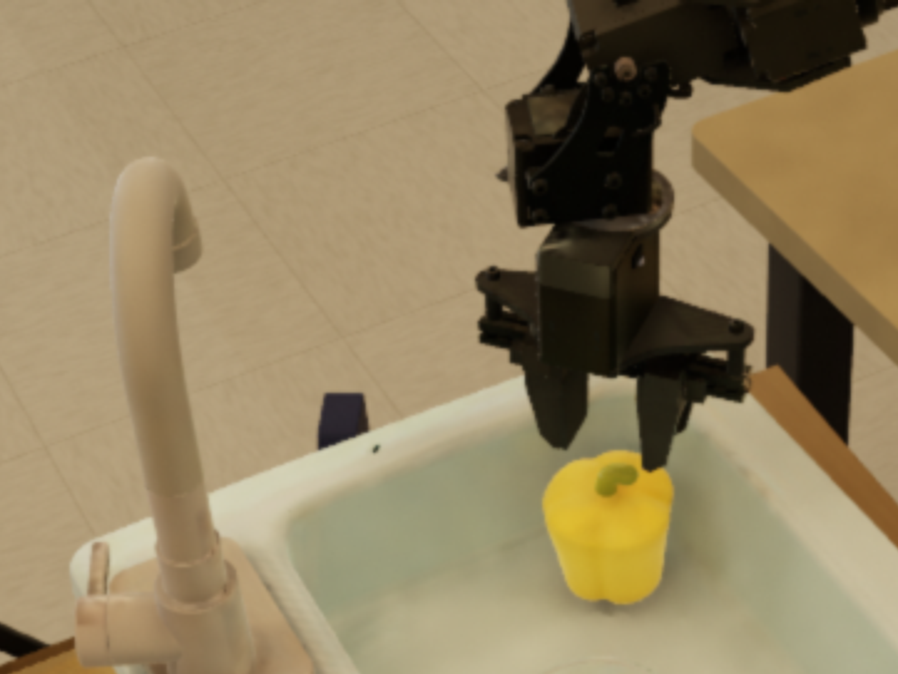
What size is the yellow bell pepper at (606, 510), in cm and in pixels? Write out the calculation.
Actual size ≈ 5.7 cm
Edge pixels: (593, 599), (615, 450)
Apparent size = √((615 - 593)² + (599 - 450)²) = 151 px
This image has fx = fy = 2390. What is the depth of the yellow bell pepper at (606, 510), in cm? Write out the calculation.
Depth = focal length × actual size / apparent size = 2390 × 5.7 / 151 = 90.2 cm
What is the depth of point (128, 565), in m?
0.88
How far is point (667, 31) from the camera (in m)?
0.74
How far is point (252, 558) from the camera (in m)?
0.88
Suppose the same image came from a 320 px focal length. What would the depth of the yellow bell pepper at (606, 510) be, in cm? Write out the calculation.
Depth = focal length × actual size / apparent size = 320 × 5.7 / 151 = 12.1 cm
